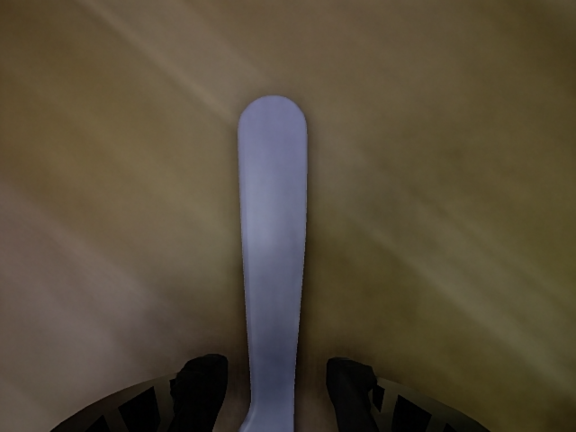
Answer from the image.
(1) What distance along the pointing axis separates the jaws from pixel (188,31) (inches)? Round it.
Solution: Roughly 1 in
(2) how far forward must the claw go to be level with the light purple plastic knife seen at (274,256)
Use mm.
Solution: Roughly 12 mm
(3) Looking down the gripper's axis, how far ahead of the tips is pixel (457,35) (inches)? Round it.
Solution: Roughly 1 in
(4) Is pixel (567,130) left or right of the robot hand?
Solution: Right
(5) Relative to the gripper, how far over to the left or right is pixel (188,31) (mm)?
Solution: 23 mm left
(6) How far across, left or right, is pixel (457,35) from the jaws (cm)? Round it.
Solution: 6 cm right
